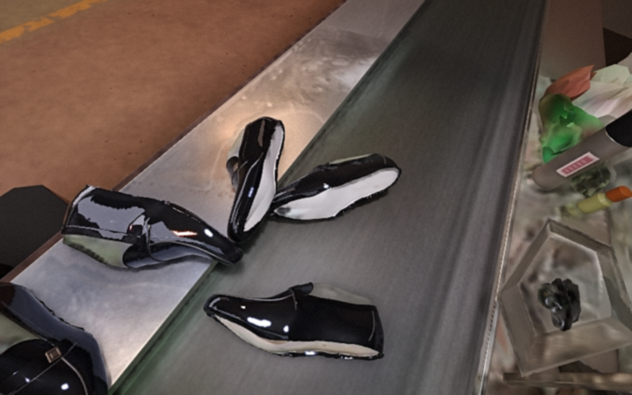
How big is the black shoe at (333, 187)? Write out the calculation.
Actual span ≈ 24.7 cm
Endpoints: (276, 218), (388, 158)
Span in the image = √((388 - 276)² + (218 - 158)²) = 127 px
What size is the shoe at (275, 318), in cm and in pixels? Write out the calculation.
Actual span ≈ 25.6 cm
Endpoints: (210, 316), (381, 322)
Span in the image = √((381 - 210)² + (322 - 316)²) = 171 px
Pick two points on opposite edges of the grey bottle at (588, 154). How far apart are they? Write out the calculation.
Actual span ≈ 6.0 cm
Endpoints: (580, 141), (595, 166)
Span in the image = √((595 - 580)² + (166 - 141)²) = 29 px
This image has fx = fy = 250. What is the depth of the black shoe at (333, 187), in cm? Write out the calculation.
Distance from the camera = focal length × actual span / span in the image = 250 × 24.7 / 127 = 48.6 cm
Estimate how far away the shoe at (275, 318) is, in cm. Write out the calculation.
Distance from the camera = focal length × actual span / span in the image = 250 × 25.6 / 171 = 37.4 cm
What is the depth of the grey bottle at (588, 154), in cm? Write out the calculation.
Distance from the camera = focal length × actual span / span in the image = 250 × 6.0 / 29 = 51.7 cm
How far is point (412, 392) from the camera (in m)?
0.391
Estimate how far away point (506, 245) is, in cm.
52.2
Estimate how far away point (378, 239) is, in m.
0.504
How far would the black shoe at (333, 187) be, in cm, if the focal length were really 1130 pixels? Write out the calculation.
Distance from the camera = focal length × actual span / span in the image = 1130 × 24.7 / 127 = 219.8 cm
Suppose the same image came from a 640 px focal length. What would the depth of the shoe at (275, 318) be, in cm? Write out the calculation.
Distance from the camera = focal length × actual span / span in the image = 640 × 25.6 / 171 = 95.8 cm
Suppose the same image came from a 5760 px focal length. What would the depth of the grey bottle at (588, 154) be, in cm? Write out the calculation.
Distance from the camera = focal length × actual span / span in the image = 5760 × 6.0 / 29 = 1191.7 cm
